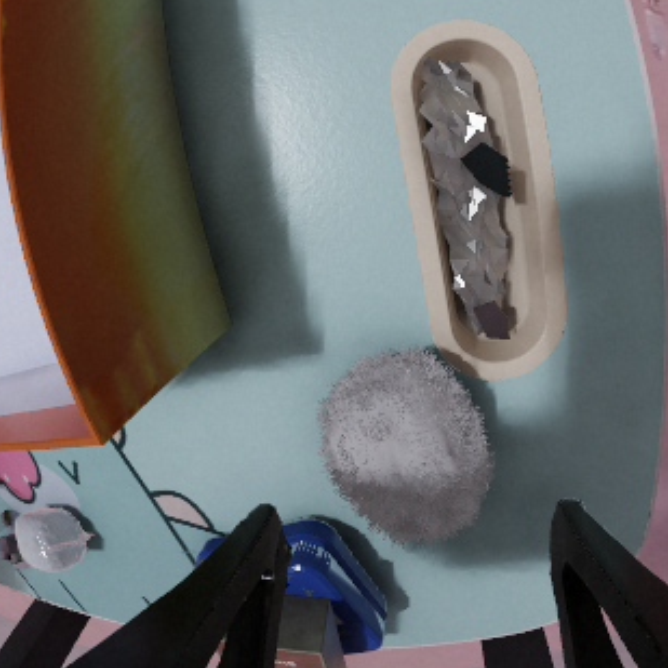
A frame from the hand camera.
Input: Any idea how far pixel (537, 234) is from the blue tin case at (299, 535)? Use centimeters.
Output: 12.6
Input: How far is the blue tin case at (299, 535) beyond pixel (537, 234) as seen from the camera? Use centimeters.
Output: 3.3
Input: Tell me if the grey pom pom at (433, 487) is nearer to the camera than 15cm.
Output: yes
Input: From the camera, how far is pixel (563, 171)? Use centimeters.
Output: 10.4
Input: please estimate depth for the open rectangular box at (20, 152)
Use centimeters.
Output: 5.9
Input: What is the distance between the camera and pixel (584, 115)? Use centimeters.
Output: 9.7
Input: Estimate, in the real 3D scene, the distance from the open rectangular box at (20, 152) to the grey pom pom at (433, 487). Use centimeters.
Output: 11.0
